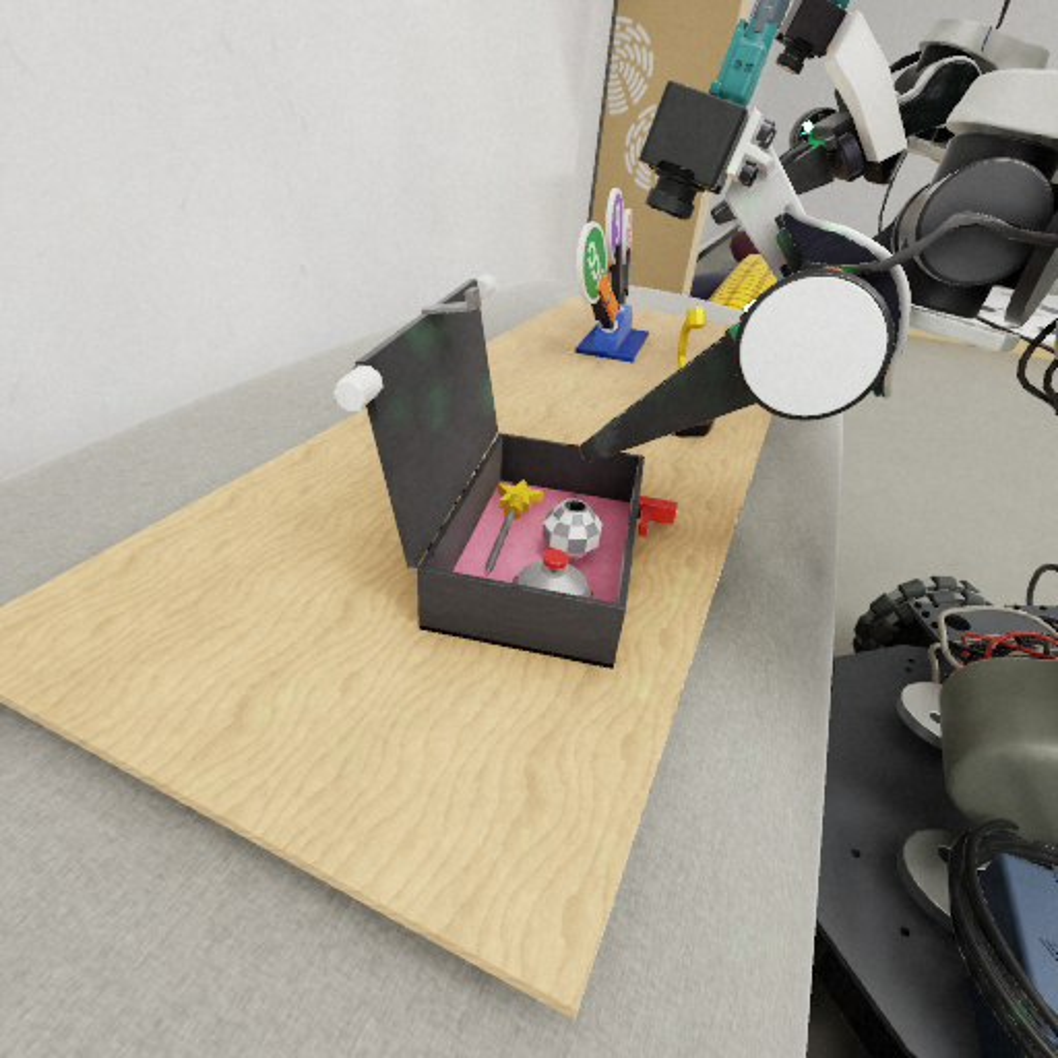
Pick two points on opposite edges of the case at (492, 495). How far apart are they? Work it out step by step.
Real size ≈ 14.4 cm
Edge pixels: (371, 351), (617, 645)
Apparent size = √((617 − 371)² + (645 − 351)²) = 383 px
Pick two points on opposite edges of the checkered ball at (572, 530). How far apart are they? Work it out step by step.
Real size ≈ 2.6 cm
Edge pixels: (556, 508), (588, 552)
Apparent size = √((588 − 556)² + (552 − 508)²) = 54 px
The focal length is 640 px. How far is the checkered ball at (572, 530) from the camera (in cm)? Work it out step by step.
Distance from the camera = focal length × real size ÷ apparent size = 640 × 2.6 ÷ 54 = 30.8 cm
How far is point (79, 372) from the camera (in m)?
0.549
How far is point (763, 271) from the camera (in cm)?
183.1
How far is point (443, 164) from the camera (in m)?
0.949
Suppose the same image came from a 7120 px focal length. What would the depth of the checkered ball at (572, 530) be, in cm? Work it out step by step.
Distance from the camera = focal length × real size ÷ apparent size = 7120 × 2.6 ÷ 54 = 342.8 cm
